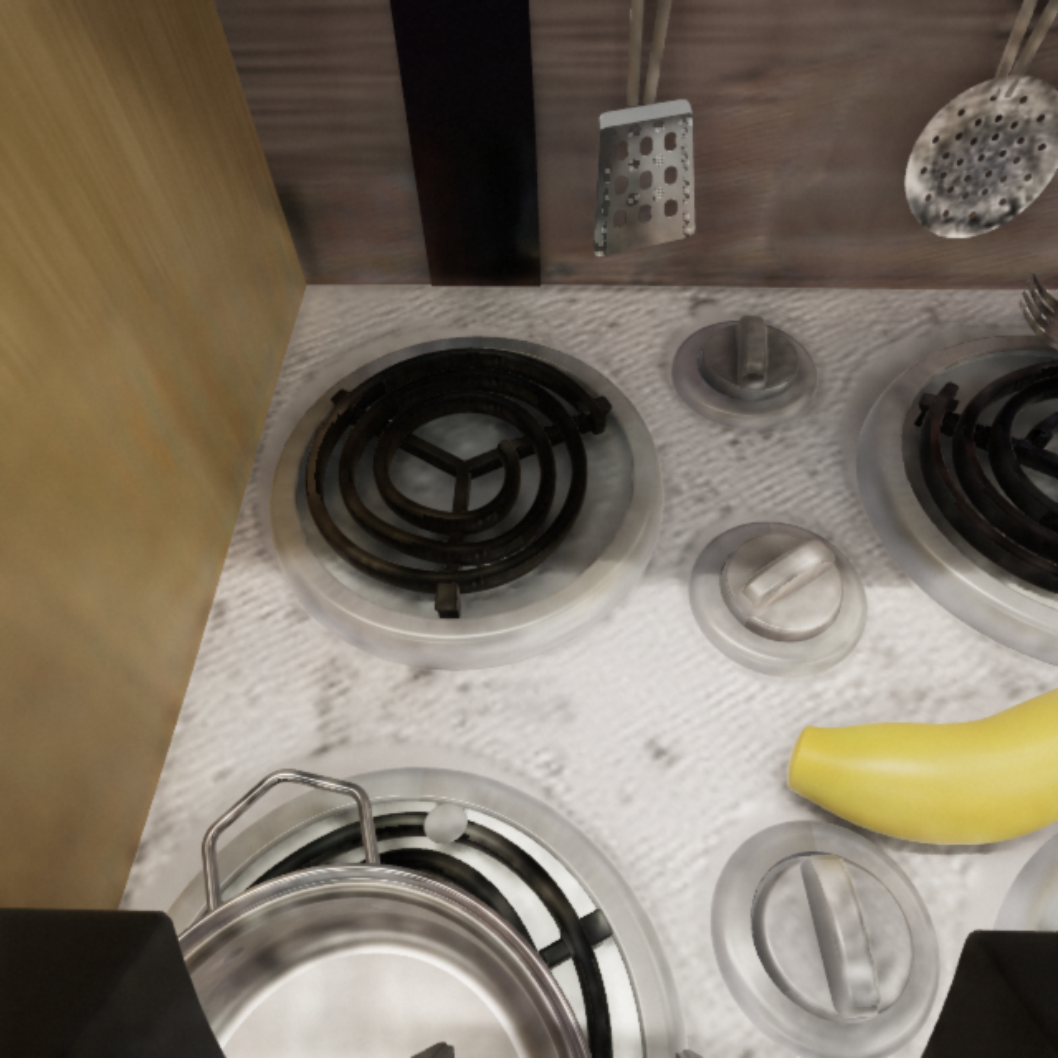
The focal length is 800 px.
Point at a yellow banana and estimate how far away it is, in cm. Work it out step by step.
Pixel: (981, 776)
Endpoints: (920, 722), (938, 844)
Apparent size = sqrt((938 - 920)^2 + (844 - 722)^2) = 123 px
Real size: about 2.9 cm
Distance = focal length * real size / apparent size = 800 * 2.9 / 123 = 18.9 cm
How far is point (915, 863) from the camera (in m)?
0.207
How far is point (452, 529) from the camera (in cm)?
25.3
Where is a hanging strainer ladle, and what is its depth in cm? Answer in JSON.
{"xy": [1017, 199], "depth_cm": 25.8}
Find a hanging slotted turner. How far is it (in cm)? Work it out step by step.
Pixel: (657, 162)
Endpoints: (600, 128), (692, 128)
Apparent size = 692 - 600 = 92 px
Real size: about 2.8 cm
Distance = focal length * real size / apparent size = 800 * 2.8 / 92 = 24.3 cm
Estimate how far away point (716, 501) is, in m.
0.273
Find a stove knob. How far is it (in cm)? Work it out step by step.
Pixel: (847, 959)
Endpoints: (782, 991), (887, 886)
Apparent size = sqrt((887 - 782)^2 + (991 - 886)^2) = 148 px
Real size: about 3.6 cm
Distance = focal length * real size / apparent size = 800 * 3.6 / 148 = 19.5 cm
